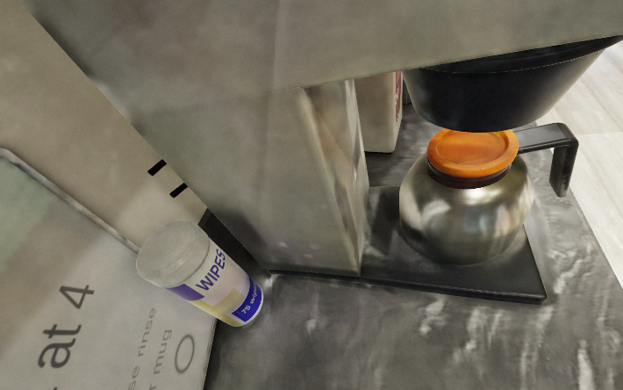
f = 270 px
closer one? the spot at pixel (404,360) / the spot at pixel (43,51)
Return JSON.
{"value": "spot at pixel (43,51)"}
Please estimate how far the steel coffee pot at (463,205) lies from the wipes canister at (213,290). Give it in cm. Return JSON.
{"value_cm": 33.1}
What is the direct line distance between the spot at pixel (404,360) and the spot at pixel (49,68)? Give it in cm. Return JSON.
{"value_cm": 53.2}
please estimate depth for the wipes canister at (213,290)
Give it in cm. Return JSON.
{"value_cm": 35.2}
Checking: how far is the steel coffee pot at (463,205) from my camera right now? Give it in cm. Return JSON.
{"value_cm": 31.8}
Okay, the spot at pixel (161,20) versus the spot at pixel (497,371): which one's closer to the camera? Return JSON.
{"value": "spot at pixel (161,20)"}
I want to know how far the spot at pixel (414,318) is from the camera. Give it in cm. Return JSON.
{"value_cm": 38.1}
